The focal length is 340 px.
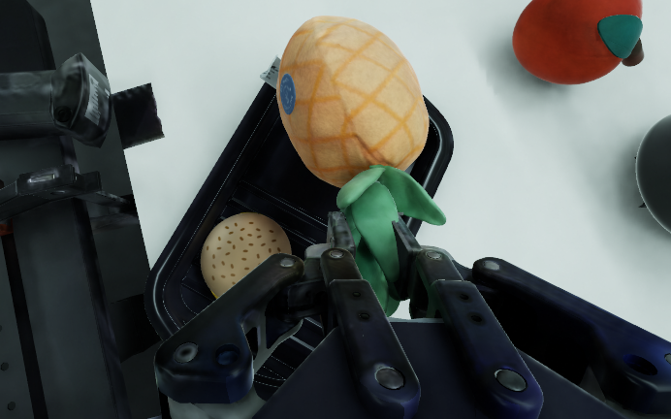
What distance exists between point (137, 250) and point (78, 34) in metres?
0.745

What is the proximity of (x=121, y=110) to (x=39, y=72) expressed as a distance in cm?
5.8

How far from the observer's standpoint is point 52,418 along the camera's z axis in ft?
0.732

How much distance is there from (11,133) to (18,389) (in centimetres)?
17.9

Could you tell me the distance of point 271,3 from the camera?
29.6 centimetres

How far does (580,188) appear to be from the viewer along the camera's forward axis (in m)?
0.314

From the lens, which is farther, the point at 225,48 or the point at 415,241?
the point at 225,48

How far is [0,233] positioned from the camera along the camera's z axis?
0.707 ft

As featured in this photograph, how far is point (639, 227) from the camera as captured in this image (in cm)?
31.7

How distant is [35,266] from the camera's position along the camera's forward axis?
9.16 inches

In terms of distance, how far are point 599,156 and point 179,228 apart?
34.8cm

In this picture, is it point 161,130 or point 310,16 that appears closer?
point 161,130

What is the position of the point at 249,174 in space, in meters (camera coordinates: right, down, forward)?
(-0.072, -0.030, 0.271)

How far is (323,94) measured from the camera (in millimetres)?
159

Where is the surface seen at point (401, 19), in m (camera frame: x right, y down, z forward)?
(0.056, -0.173, 0.312)

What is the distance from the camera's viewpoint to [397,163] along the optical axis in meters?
0.171

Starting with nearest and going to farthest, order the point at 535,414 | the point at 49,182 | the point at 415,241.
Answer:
the point at 535,414 < the point at 415,241 < the point at 49,182
